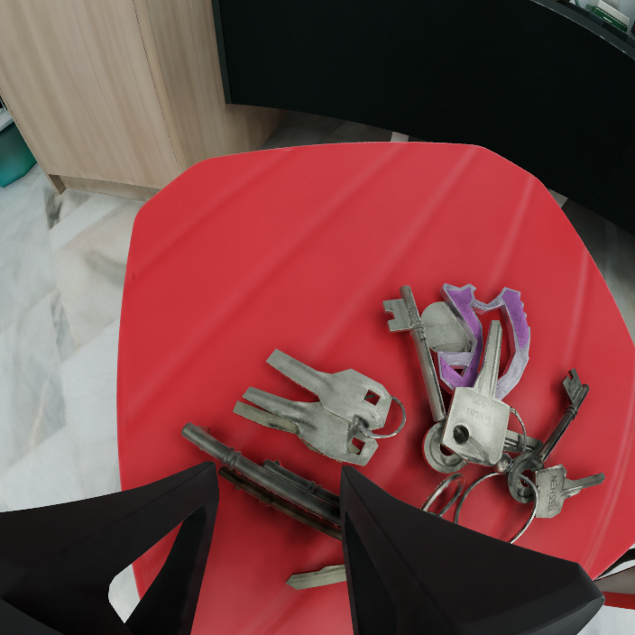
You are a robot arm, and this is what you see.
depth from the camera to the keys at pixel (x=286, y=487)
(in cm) I'd say 9.1cm.
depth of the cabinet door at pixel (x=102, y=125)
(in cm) I'd say 50.4cm.
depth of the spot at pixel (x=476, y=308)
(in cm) I'd say 13.4cm.
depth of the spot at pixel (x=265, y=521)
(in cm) I'd say 9.8cm.
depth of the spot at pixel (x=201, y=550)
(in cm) I'd say 7.0cm.
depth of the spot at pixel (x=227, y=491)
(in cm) I'd say 10.2cm.
